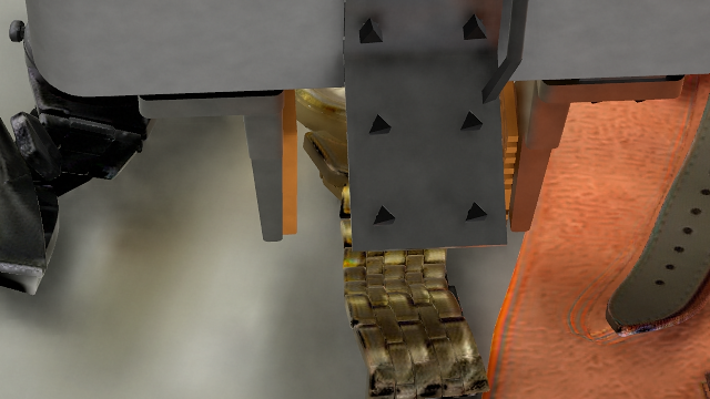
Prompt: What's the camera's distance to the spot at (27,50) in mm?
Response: 630 mm.

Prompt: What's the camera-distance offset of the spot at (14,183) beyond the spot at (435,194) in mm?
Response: 101 mm.

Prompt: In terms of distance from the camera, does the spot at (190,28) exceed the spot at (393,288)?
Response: No.

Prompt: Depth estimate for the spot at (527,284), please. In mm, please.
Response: 594 mm.

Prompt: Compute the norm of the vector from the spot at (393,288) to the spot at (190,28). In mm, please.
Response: 100 mm.

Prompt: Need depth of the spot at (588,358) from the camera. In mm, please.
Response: 575 mm.

